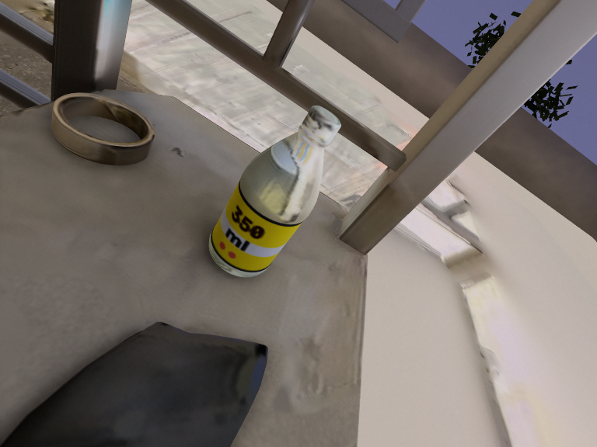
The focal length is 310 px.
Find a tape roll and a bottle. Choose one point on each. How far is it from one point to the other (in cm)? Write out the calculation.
Tape roll: at (76, 144), depth ≈ 30.4 cm
Bottle: at (293, 163), depth ≈ 24.1 cm
Difference in the image plane ≈ 21.7 cm
Depth difference = 30.4 - 24.1 = 6.3 cm
Straight-line distance = sqrt(difference in the image plane^2 + depth difference^2) = sqrt(21.7^2 + 6.3^2) = 22.6 cm
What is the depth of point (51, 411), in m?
0.166
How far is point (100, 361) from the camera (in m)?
0.193
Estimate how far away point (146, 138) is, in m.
0.346
